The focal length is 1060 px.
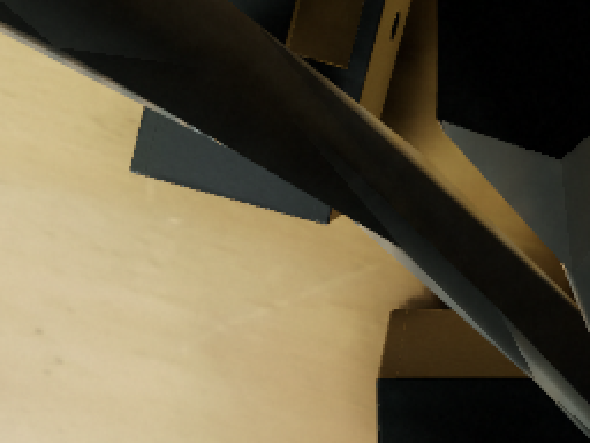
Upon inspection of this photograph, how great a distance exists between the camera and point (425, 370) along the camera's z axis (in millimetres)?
187

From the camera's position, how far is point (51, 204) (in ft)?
0.768

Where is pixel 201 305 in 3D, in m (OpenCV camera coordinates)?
(-0.019, 0.018, 0.234)

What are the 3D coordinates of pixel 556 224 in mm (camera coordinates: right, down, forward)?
(5, 0, 21)

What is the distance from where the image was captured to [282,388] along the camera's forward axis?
234 mm

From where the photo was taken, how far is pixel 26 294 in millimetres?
239

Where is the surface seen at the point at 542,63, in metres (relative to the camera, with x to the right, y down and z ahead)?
(0.005, -0.003, 0.023)

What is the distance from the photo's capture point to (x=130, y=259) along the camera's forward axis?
234 mm

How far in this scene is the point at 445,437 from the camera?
185 mm

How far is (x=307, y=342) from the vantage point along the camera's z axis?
0.232 metres

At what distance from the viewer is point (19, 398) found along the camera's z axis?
0.800 ft

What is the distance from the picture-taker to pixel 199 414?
238mm
